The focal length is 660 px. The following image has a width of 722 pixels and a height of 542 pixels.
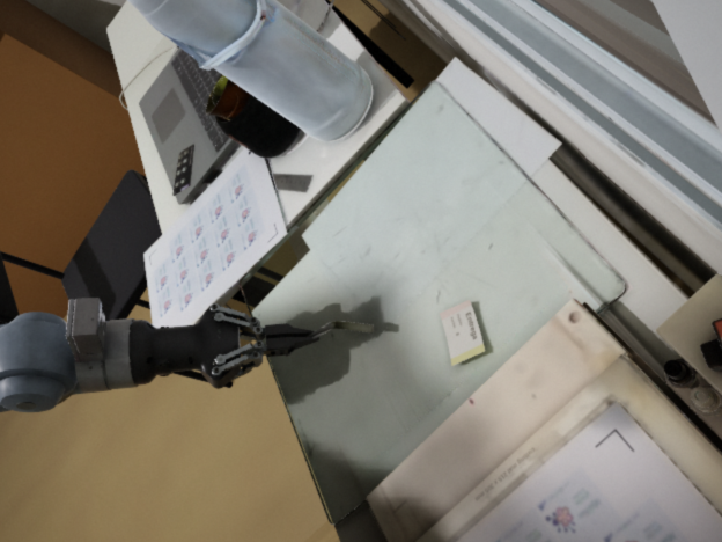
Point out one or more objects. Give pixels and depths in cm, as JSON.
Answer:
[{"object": "delivery slip", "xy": [461, 330], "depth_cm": 65.5}, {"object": "slender metal utensil", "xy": [323, 330], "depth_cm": 73.3}, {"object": "printed sticker sheet", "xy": [223, 210], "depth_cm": 100.0}, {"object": "beige desktop machine", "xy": [507, 452], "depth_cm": 55.1}, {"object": "pale blue cylinder", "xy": [256, 39], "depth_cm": 73.4}]

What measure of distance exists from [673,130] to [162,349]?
52.8 centimetres

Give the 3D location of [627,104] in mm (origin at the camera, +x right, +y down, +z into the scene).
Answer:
(170, -106, 419)

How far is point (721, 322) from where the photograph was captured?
37.3 centimetres

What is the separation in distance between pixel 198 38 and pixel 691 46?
0.654m

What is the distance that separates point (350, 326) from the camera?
2.333 ft

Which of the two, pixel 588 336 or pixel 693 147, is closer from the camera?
pixel 693 147

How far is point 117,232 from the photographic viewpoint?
1.861 meters

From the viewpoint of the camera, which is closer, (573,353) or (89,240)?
(573,353)

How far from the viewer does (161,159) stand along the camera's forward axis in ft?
3.799

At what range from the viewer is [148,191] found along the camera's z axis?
1.826 metres

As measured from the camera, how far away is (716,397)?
0.412m

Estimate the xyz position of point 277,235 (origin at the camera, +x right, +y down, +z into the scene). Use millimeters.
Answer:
(-113, -48, 891)

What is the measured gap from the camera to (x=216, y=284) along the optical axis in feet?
3.116

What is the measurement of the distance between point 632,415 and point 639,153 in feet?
0.672

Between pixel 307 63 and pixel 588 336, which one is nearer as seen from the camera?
pixel 588 336

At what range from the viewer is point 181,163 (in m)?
1.102

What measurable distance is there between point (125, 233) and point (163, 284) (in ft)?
2.830
